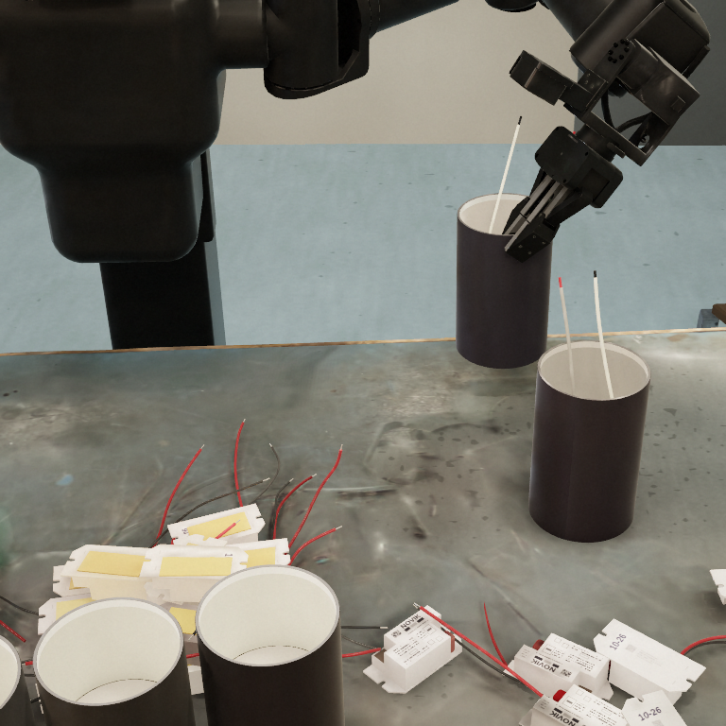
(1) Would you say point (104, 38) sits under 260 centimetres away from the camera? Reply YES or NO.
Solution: YES
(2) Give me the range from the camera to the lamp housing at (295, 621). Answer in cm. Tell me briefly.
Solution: About 96.7 centimetres from the camera.
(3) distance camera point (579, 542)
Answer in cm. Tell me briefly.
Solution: Depth: 120.6 centimetres.
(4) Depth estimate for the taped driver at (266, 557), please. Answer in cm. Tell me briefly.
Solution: Roughly 115.5 centimetres.
